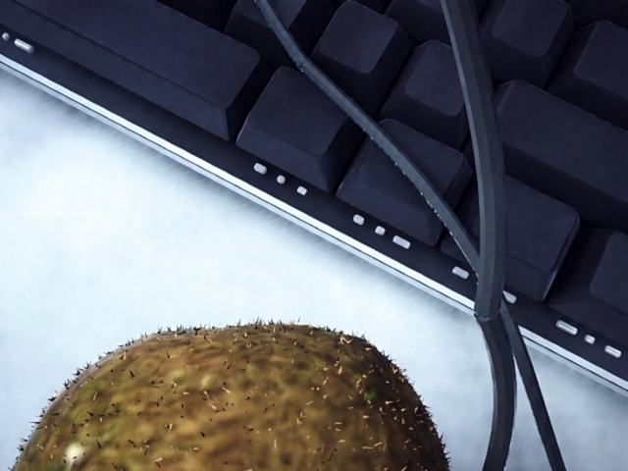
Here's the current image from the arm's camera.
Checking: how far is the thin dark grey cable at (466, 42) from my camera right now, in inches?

Looks like 2.5 inches.

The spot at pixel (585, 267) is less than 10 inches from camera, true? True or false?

true

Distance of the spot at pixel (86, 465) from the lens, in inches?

2.8 inches, roughly.

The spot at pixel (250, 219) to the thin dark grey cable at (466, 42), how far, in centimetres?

Around 11.5 centimetres, point to point.

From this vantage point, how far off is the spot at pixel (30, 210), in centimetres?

That's 17.3 centimetres.

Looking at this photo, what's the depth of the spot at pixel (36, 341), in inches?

Maybe 6.5 inches.

